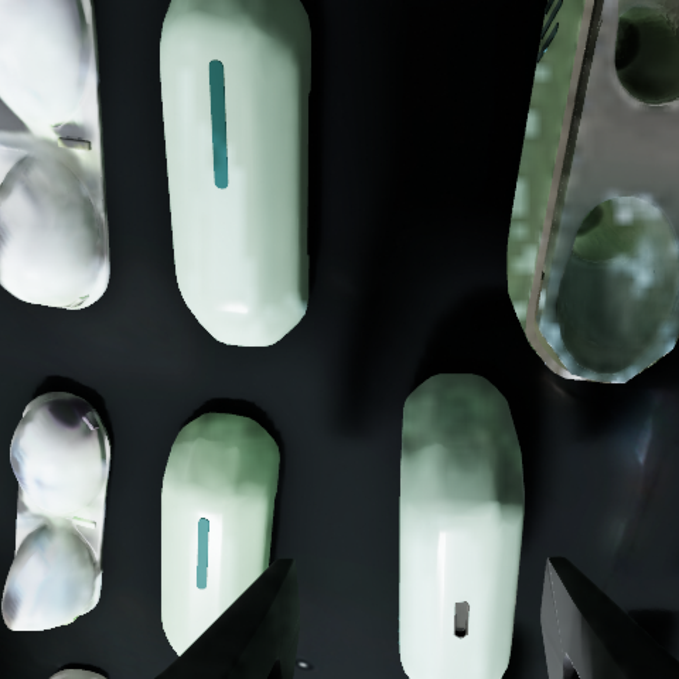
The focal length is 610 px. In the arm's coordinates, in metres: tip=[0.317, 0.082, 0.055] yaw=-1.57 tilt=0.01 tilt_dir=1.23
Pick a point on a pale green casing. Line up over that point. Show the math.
Pale green casing: at (236, 129)
Spot straight below the gripper: (421, 494)
Offset right in the picture: about -0.027 m
Offset up in the picture: about 0.072 m
Picture right, in the arm's axes = (cos(yaw), sin(yaw)) = (cos(-1.57), sin(-1.57)) = (0.001, -1.000)
Picture up, in the arm's axes = (-sin(yaw), cos(yaw)) = (1.000, 0.001)
Move = offset right * picture right + offset up * picture up = -0.027 * (0.001, -1.000) + 0.072 * (1.000, 0.001) = (0.072, 0.027) m
New position = tip + move = (0.317, 0.082) + (0.072, 0.027) = (0.389, 0.109) m
Length of the move = sqrt(0.072^2 + 0.027^2) = 0.077 m
Lined up before the move (within 0.02 m)? 0.077 >= 0.02, so no
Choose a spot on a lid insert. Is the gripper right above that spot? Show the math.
Lid insert: at (26, 144)
Spot straight below the gripper: (421, 494)
Offset right in the picture: about -0.064 m
Offset up in the picture: about 0.068 m
Picture right, in the arm's axes = (cos(yaw), sin(yaw)) = (cos(-1.57), sin(-1.57)) = (0.001, -1.000)
Picture up, in the arm's axes = (-sin(yaw), cos(yaw)) = (1.000, 0.001)
Move = offset right * picture right + offset up * picture up = -0.064 * (0.001, -1.000) + 0.068 * (1.000, 0.001) = (0.068, 0.064) m
New position = tip + move = (0.317, 0.082) + (0.068, 0.064) = (0.385, 0.146) m
Length of the move = sqrt(0.068^2 + 0.064^2) = 0.093 m
Lined up (within 0.02 m)? 0.093 >= 0.02, so no
